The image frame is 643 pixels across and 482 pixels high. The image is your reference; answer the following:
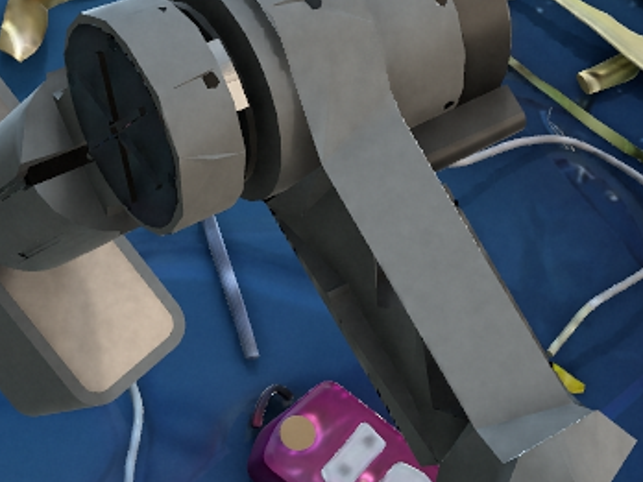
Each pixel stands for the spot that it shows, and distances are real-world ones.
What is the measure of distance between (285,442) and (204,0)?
38.5cm

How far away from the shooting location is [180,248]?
2.573 ft

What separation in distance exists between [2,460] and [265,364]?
0.437 ft

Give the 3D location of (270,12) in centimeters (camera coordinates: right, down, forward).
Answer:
(-1.2, -5.3, 36.6)

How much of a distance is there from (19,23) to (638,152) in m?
0.34

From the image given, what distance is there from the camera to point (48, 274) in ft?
1.68

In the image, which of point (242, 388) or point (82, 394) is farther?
point (242, 388)

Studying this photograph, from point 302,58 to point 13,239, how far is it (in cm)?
12.6

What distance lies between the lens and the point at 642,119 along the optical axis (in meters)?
0.88

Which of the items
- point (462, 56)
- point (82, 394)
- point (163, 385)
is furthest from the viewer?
point (163, 385)

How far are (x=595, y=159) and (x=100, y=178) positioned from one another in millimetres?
498

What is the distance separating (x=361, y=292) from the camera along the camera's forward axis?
0.40 m

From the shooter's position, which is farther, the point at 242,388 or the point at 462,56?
the point at 242,388

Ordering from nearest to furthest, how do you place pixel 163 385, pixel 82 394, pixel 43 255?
pixel 43 255
pixel 82 394
pixel 163 385

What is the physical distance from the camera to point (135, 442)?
73.7 cm

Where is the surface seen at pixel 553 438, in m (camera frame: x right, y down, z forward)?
(0.052, 0.044, 0.350)

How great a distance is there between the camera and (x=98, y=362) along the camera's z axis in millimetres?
515

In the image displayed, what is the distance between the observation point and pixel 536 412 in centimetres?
36.6

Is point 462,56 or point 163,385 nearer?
point 462,56

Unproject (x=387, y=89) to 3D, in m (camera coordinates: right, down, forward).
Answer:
(0.016, -0.037, 0.381)

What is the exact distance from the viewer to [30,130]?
409 millimetres

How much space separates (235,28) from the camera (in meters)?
0.37

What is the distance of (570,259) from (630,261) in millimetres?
35
